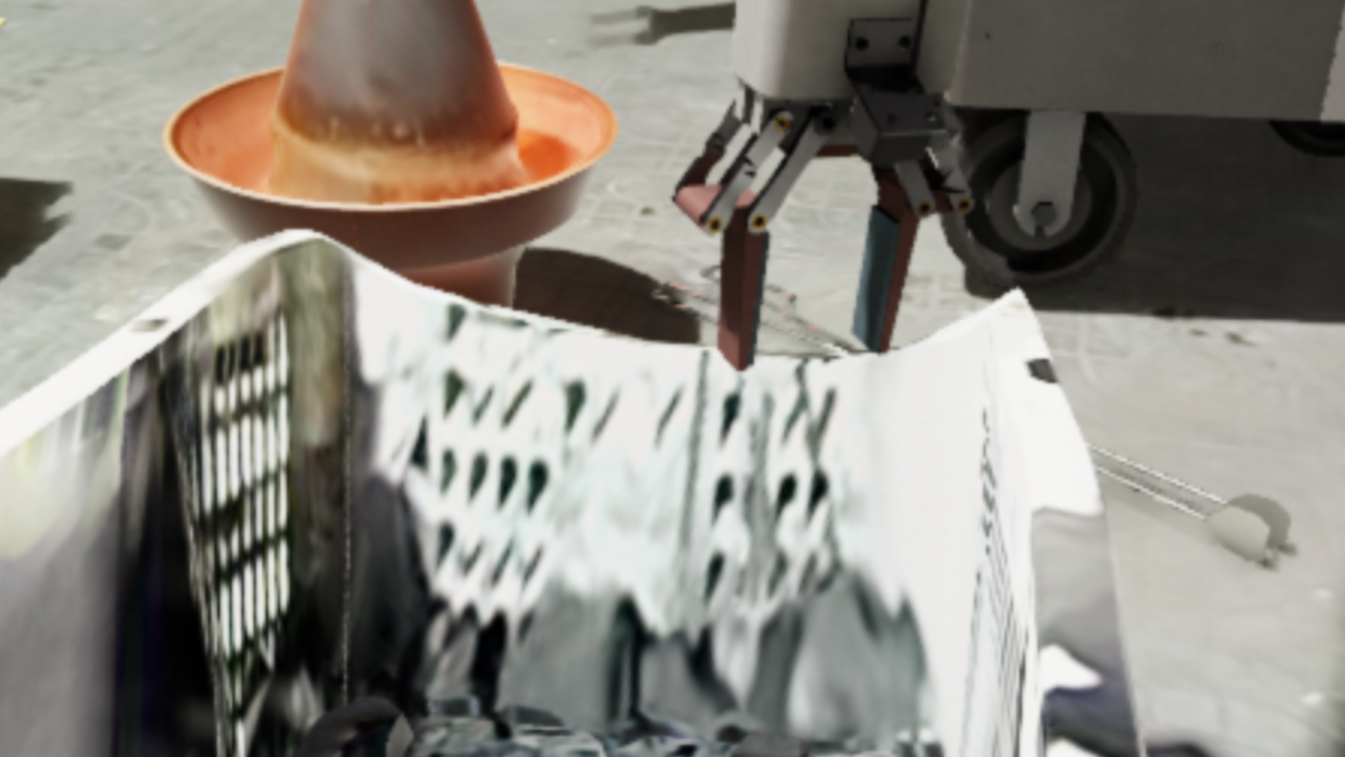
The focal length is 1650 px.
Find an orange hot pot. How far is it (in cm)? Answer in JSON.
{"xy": [484, 161], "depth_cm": 115.6}
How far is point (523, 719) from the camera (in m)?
0.839
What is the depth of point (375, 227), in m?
1.076
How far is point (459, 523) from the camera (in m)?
0.820
